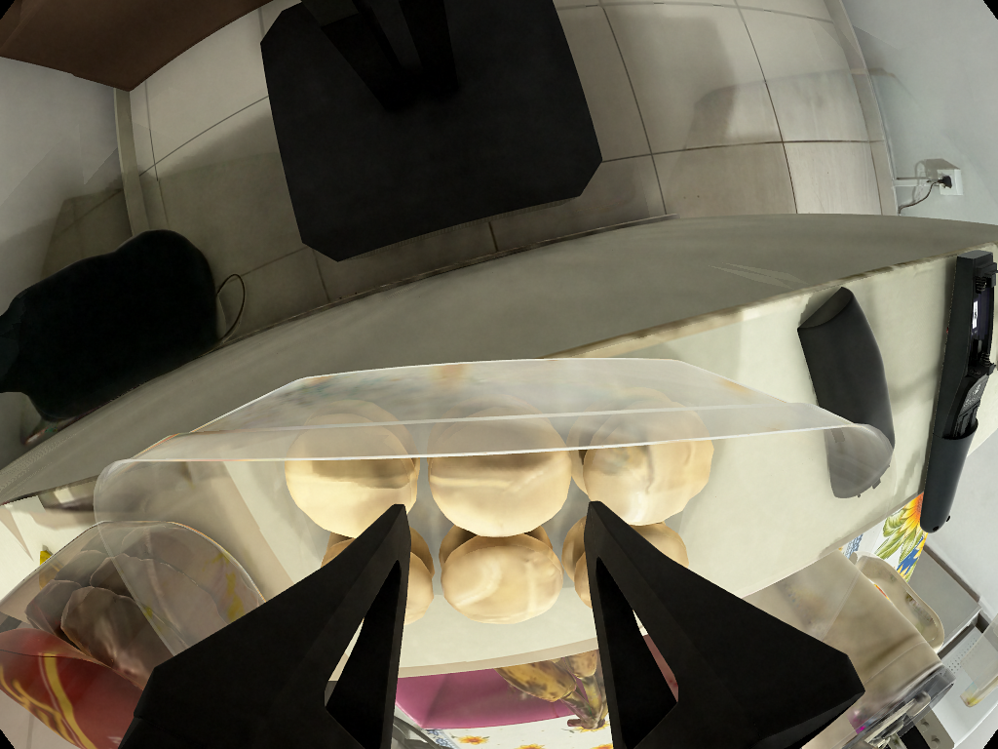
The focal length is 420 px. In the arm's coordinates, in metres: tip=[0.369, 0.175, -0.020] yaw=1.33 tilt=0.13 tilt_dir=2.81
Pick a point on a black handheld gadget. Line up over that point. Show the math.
Black handheld gadget: at (971, 313)
Where the gripper would land: (496, 495)
Gap right in the picture ≈ 0.241 m
Gap up in the picture ≈ 0.062 m
Picture right, in the arm's axes = (cos(yaw), sin(yaw)) = (cos(1.33), sin(1.33)) = (0.238, 0.971)
Picture up, in the arm's axes = (-sin(yaw), cos(yaw)) = (-0.971, 0.238)
Move = gap right × picture right + gap up × picture up = 0.241 × (0.238, 0.971) + 0.062 × (-0.971, 0.238) = (-0.003, 0.249) m
Target = tip + move = (0.369, 0.175) + (-0.003, 0.249) = (0.366, 0.424) m
Distance to move = √((-0.003)² + 0.249²) = 0.249 m
Already lined up (within 0.02 m)? 0.249 ≥ 0.02, so no
